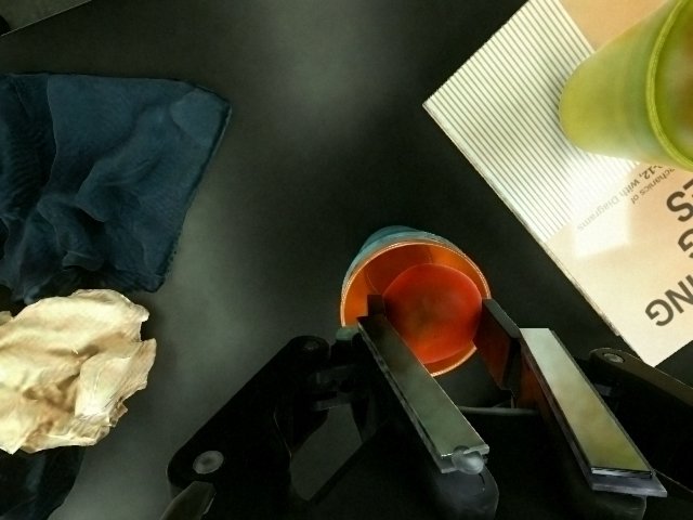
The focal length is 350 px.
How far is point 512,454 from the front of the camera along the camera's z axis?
0.251 ft

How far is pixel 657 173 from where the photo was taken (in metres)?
0.220

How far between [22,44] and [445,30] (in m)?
0.296

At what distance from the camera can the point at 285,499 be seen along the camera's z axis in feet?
0.228

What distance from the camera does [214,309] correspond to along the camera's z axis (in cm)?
30.0

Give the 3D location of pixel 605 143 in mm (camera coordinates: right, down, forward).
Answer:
(126, -57, 173)

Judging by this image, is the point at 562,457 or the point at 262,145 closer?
the point at 562,457

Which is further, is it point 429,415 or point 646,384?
point 646,384

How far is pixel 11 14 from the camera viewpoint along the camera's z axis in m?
0.900

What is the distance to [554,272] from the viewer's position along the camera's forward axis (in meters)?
0.281

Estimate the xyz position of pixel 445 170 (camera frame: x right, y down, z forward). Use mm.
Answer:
(74, -66, 263)

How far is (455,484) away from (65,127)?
0.304 metres

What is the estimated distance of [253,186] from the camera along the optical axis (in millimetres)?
271

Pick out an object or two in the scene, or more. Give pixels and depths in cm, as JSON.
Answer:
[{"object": "yellow cup", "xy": [618, 74], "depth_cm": 14.7}, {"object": "beige cloth", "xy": [82, 392], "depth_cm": 24.2}]

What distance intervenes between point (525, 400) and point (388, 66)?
0.227m

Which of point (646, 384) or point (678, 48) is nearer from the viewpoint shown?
point (646, 384)

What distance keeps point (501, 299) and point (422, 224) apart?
0.091 meters

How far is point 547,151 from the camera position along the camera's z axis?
217 millimetres
